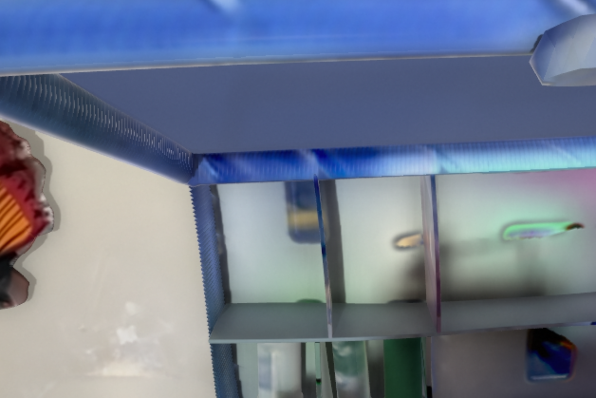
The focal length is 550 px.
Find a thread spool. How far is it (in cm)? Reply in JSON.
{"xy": [284, 368], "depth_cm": 21.7}
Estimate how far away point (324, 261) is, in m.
0.189
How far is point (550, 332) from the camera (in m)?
0.231
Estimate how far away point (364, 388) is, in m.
0.224
